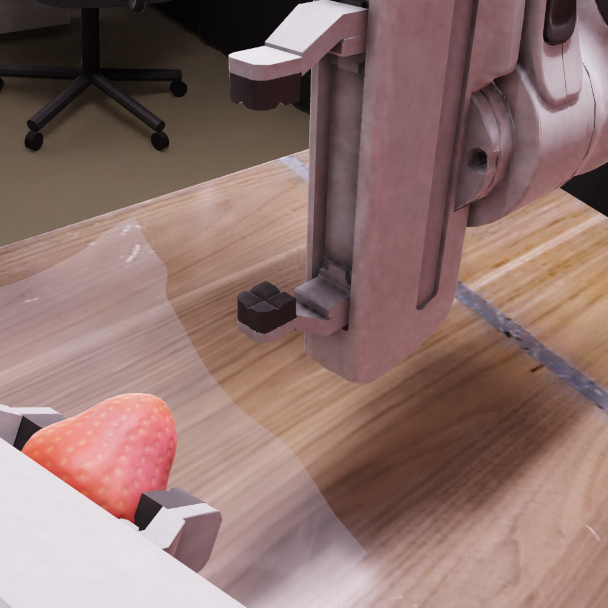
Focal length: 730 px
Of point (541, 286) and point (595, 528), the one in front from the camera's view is point (595, 528).
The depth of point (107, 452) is seven inches.
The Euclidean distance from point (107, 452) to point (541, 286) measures nineteen inches.
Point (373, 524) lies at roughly sixteen inches from the camera.
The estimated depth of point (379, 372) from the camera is thirteen inches.
